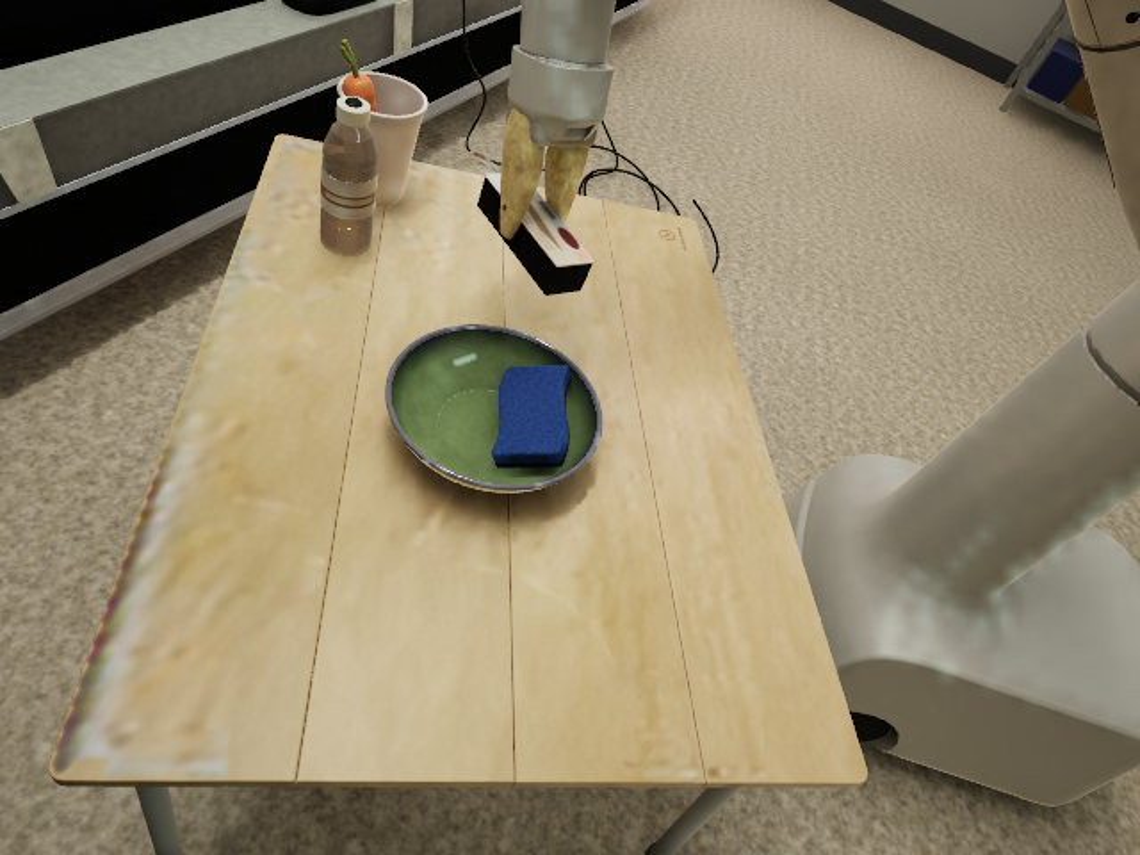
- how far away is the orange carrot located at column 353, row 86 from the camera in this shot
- 845 millimeters.
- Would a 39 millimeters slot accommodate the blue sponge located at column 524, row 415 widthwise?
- Nope.
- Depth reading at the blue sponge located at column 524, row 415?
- 723 millimeters.
